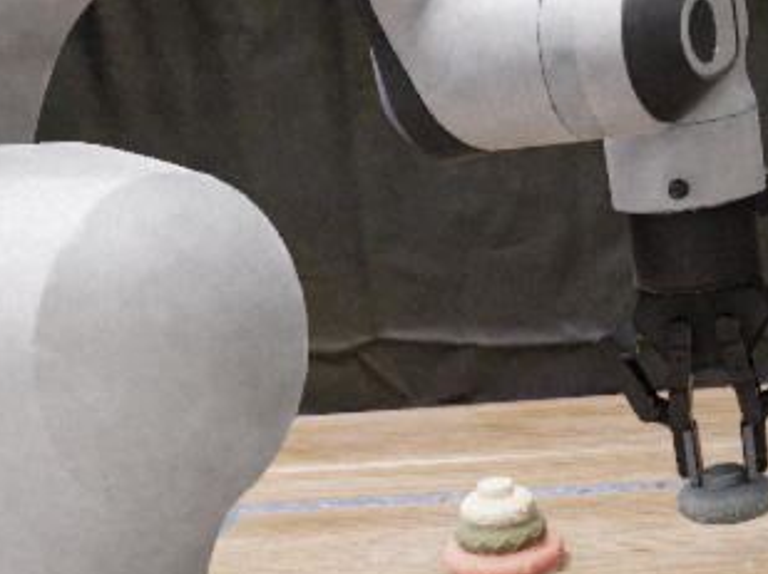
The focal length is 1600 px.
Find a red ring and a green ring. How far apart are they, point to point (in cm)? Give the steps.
Red ring: at (555, 545), depth ≈ 112.8 cm
Green ring: at (490, 545), depth ≈ 111.0 cm
Difference across the image ≈ 4.6 cm
Depth difference = 112.8 - 111.0 = 1.8 cm
Total distance = √(difference across the image² + depth difference²) = √(4.6² + 1.8²) = 4.9 cm
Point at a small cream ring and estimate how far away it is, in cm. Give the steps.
Position in the image: (503, 498)
Opposite edges: (462, 503), (536, 503)
Size in pixels = 536 - 462 = 74 px
Physical size ≈ 5.2 cm
Distance = focal length · physical size / size in pixels = 1600 · 5.2 / 74 = 112.4 cm
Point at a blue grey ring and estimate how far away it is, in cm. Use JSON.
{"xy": [719, 500], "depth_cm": 94.3}
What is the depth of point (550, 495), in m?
1.277
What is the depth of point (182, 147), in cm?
152.3
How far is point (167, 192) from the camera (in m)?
0.403
